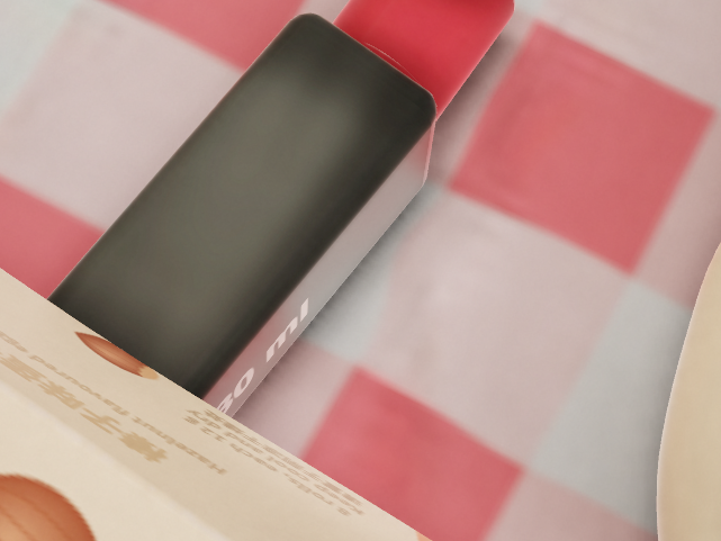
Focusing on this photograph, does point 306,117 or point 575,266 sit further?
point 575,266

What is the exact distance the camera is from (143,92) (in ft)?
1.545

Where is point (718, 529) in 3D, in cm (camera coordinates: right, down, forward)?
(6.0, 4.3, 40.8)

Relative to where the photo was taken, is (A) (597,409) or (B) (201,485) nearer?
(B) (201,485)

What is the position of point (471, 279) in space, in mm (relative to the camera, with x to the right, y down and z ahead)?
(21, 2, 459)

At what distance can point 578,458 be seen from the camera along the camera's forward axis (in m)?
0.447

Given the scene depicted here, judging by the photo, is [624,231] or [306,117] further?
[624,231]

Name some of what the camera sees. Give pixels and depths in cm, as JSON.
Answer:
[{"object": "black bottle", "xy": [341, 177], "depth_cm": 42.6}]

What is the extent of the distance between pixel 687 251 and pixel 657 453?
0.133ft

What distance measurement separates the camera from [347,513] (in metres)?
0.385

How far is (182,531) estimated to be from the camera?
35.5 cm

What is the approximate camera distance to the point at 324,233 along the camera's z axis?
0.423 meters

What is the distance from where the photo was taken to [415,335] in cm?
45.4

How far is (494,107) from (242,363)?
0.269 feet

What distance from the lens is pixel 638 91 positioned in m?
0.474

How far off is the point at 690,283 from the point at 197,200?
9.8 cm

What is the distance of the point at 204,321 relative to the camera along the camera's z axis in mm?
415
